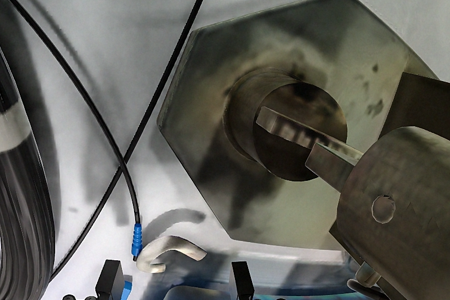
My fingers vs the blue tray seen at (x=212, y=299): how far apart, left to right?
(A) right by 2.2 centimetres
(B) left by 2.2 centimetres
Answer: (A)
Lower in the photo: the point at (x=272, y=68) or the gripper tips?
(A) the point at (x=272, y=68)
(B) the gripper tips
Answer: (B)
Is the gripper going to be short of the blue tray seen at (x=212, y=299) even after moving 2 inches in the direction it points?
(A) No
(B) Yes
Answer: (A)
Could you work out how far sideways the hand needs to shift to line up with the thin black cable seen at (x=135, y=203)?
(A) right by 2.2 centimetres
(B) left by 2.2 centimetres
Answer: (B)
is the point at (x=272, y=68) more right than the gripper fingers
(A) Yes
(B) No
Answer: (A)
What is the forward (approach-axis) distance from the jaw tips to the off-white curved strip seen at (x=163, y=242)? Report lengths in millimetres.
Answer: 22 millimetres.
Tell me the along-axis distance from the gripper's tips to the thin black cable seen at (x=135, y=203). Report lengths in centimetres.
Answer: 2.9 centimetres.
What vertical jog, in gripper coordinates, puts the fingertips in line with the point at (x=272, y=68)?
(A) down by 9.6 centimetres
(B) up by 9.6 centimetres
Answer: (B)
